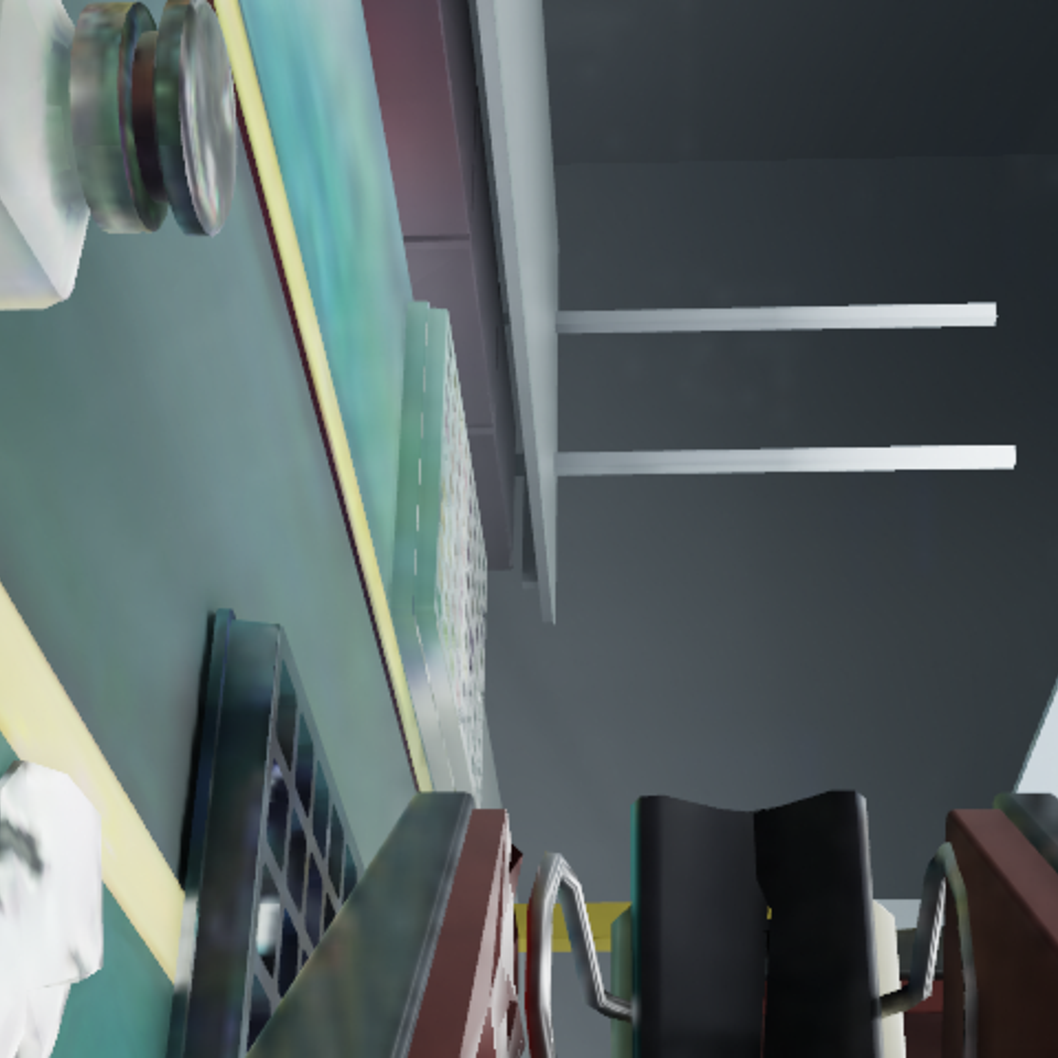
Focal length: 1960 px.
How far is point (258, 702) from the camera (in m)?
0.912
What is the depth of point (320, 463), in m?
1.274
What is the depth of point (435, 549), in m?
1.618
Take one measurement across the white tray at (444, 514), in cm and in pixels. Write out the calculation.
Physical span ≈ 45.1 cm
Edge pixels: (433, 780), (446, 308)
Span in pixels = √((446 − 433)² + (780 − 308)²) = 472 px
